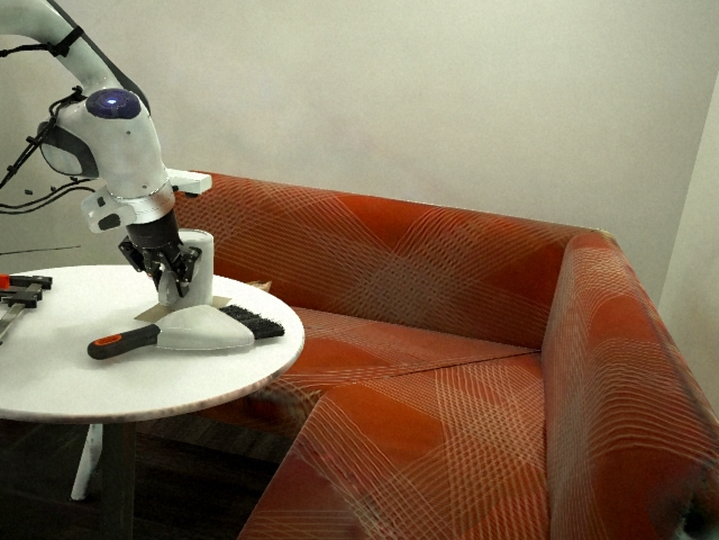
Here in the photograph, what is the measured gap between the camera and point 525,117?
2120 millimetres

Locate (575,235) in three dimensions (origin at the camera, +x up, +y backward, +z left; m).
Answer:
(0.091, -1.913, -0.577)

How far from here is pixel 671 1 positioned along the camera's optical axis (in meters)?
1.965

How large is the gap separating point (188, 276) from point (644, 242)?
1512mm

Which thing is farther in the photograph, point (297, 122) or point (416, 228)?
point (297, 122)

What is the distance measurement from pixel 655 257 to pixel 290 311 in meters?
1.340

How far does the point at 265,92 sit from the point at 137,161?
4.424 ft

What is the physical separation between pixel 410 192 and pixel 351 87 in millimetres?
372

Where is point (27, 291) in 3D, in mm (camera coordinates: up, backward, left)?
(-36, -1183, 548)

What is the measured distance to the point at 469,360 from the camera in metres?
1.838

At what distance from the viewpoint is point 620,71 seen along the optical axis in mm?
2036

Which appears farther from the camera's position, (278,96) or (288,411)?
(278,96)

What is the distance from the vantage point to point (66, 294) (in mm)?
1242

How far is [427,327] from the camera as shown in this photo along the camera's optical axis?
2.052m

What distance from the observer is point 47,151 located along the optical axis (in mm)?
998

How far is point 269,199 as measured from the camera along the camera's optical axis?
207.5cm

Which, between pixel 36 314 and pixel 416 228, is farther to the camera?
pixel 416 228
